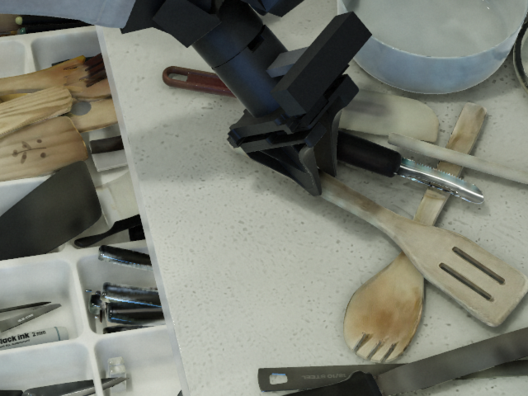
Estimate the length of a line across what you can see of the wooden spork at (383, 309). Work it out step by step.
Physical size ≈ 6.5 cm
Endpoints: (362, 284), (411, 341)
Size in pixels = √((411 - 362)² + (341 - 284)²) = 75 px
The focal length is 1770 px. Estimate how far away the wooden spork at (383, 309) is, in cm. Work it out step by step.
Depth = focal length × physical size / size in pixels = 1770 × 6.5 / 75 = 153.4 cm
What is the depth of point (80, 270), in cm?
162.2
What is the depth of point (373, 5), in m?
1.683
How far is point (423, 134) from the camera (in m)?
1.585
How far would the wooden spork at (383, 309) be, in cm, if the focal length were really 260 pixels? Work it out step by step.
Depth = focal length × physical size / size in pixels = 260 × 6.5 / 75 = 22.5 cm
